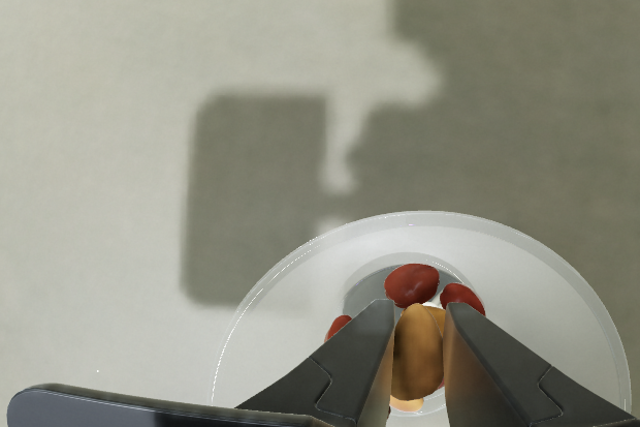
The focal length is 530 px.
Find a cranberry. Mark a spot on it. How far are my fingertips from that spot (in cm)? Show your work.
Where the fingertips would meet: at (415, 324), depth ≈ 11.2 cm
Cranberry: at (423, 284), depth ≈ 14.5 cm
Ahead = object depth − fingertip depth = 14.5 − 11.2 = 3.3 cm
Right of the fingertips ≈ 0.3 cm
Down from the fingertips ≈ -0.6 cm
Total distance = √(ahead² + right² + down²) = √(3.3² + 0.3² + (-0.6)²) = 3.4 cm
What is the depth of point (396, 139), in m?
0.166
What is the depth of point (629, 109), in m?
0.166
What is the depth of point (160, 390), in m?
0.170
